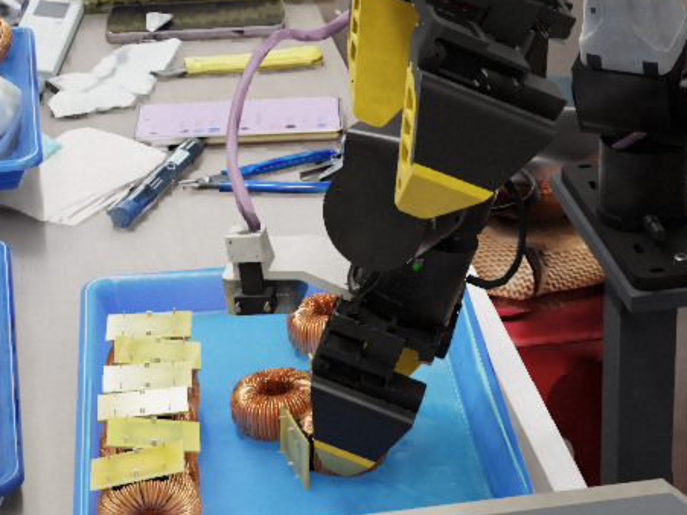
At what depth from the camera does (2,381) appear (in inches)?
51.24

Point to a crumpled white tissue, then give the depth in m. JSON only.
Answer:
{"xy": [136, 83], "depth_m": 1.812}

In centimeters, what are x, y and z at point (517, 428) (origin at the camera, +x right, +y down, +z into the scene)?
(10.3, 10.2, 128.6)

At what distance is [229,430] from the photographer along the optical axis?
1292 mm

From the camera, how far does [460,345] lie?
1.350m

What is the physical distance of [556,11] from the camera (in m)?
0.848

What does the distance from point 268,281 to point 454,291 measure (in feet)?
0.340

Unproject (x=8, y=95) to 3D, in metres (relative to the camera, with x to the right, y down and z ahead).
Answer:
(-0.241, -0.117, 1.563)

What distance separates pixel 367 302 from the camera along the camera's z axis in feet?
3.876

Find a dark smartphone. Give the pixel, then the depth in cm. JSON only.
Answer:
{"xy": [186, 17], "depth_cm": 194.2}

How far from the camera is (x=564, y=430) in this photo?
2458 mm

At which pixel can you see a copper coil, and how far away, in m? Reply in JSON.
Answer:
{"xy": [169, 500], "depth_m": 1.145}

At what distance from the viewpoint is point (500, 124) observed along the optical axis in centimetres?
83.3

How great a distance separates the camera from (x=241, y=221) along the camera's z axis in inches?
61.70

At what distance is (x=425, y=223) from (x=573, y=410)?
1.403m

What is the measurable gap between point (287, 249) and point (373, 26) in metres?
0.293

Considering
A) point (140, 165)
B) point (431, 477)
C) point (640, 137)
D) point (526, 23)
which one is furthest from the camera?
point (140, 165)

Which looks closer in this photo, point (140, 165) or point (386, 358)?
point (386, 358)

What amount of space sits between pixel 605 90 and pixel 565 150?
0.651 metres

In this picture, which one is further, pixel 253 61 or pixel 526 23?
pixel 253 61
